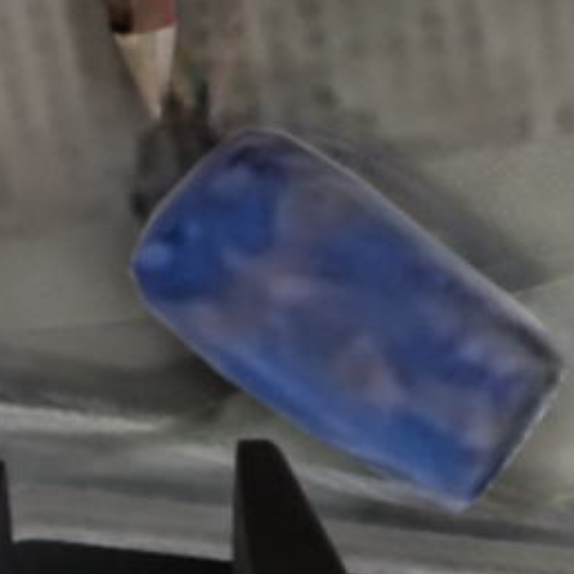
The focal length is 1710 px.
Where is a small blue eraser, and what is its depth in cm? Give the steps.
Position in the image: (364, 290)
Endpoints: (176, 186), (515, 453)
Size in the image = √((515 - 176)² + (453 - 186)²) = 432 px
Actual size ≈ 4.9 cm
Depth = focal length · actual size / size in the image = 1710 · 4.9 / 432 = 19.4 cm
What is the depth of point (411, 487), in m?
0.195
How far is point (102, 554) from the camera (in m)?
0.196
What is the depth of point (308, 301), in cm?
18.3
